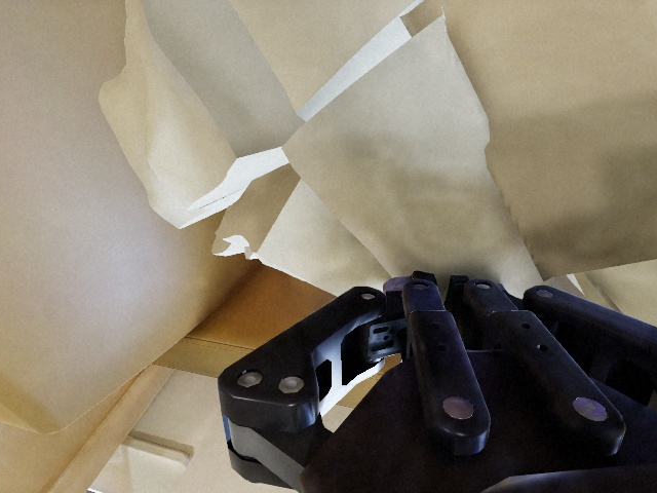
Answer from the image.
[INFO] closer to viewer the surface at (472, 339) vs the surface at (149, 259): The surface at (472, 339)
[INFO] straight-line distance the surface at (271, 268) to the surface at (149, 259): 0.226 m
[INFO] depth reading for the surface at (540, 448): 0.069 m
